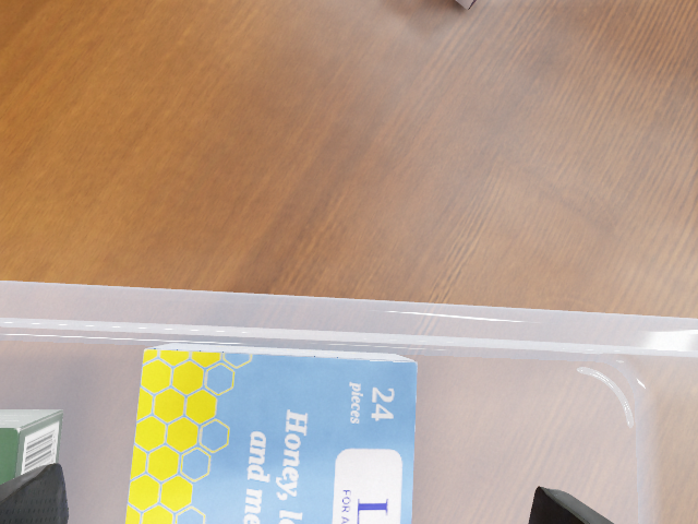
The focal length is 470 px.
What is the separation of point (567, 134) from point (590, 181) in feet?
0.069

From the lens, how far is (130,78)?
17.1 centimetres

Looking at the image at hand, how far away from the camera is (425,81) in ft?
0.608

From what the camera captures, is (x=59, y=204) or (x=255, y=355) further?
(x=59, y=204)

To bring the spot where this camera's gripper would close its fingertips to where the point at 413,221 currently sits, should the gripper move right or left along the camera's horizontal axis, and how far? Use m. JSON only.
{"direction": "right", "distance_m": 0.033}

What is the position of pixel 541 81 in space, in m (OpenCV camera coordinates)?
(0.079, -0.074, 0.192)

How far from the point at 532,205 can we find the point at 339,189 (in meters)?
0.077

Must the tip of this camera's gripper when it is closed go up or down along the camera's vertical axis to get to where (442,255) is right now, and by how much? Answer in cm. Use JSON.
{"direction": "up", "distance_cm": 5.2}

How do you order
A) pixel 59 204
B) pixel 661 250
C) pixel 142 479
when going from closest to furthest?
pixel 142 479
pixel 59 204
pixel 661 250

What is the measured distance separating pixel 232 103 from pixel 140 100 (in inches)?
1.30

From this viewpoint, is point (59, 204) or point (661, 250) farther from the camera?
point (661, 250)

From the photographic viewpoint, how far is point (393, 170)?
17.9cm

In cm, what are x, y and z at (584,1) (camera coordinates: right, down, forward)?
(10.0, -11.0, 19.9)

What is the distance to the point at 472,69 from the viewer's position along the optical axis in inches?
7.42

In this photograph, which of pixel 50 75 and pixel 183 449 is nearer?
pixel 183 449

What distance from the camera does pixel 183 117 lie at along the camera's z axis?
172 mm

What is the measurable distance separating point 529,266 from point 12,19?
0.211 meters

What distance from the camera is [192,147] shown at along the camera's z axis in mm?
171

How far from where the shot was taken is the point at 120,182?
0.166m

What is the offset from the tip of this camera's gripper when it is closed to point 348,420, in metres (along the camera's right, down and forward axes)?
(0.008, -0.004, 0.037)

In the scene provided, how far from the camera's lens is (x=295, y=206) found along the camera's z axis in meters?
0.173

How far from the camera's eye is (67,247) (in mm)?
161

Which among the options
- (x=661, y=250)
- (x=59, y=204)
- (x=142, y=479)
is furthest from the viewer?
(x=661, y=250)

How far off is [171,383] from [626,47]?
0.219 metres

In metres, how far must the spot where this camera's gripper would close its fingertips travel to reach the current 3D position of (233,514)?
0.042

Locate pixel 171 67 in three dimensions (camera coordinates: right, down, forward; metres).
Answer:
(-0.066, -0.072, 0.173)

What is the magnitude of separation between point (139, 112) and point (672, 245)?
214mm
